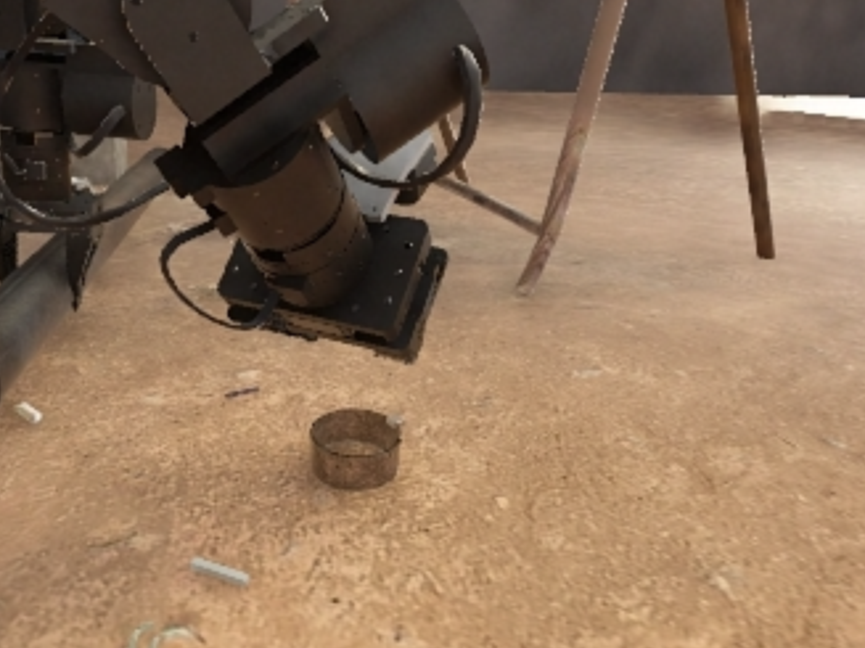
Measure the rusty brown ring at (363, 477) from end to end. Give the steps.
Real size: about 5.7 cm
Edge pixels: (309, 445), (399, 455)
Size in the image = sqrt((399 - 309)^2 + (455 - 445)^2) = 91 px
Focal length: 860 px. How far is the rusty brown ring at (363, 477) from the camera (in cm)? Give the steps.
Distance from the camera = focal length * real size / size in the image = 860 * 5.7 / 91 = 53.9 cm
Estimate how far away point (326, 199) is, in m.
0.376
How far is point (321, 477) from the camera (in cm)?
55.4
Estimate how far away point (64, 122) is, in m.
0.712
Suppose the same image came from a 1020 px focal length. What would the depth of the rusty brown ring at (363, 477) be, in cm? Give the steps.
Distance from the camera = focal length * real size / size in the image = 1020 * 5.7 / 91 = 63.9 cm
